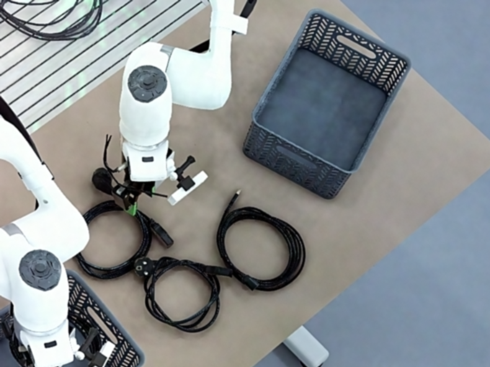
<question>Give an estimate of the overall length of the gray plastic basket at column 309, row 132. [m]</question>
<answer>That's around 0.33 metres.</answer>
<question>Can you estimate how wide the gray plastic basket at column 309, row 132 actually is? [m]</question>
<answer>roughly 0.22 metres</answer>
